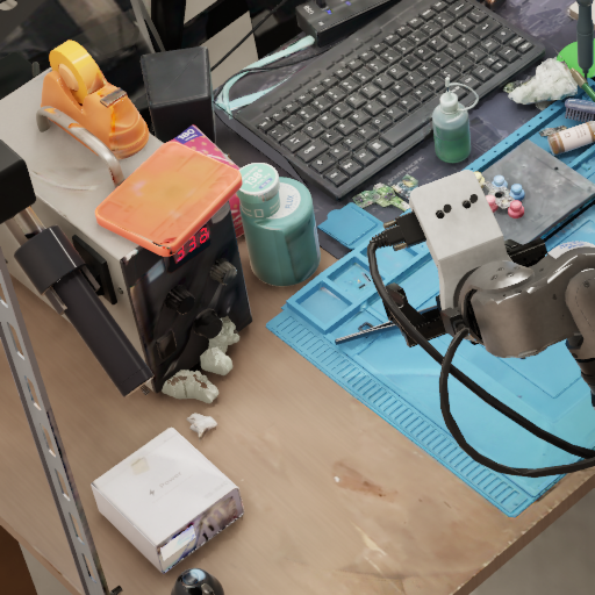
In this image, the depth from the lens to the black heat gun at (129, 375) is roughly 5.4ft.
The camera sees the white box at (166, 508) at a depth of 5.3ft.
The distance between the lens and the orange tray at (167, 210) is 5.4ft.
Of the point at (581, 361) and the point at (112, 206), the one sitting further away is the point at (112, 206).
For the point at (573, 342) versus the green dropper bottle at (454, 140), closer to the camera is the point at (573, 342).
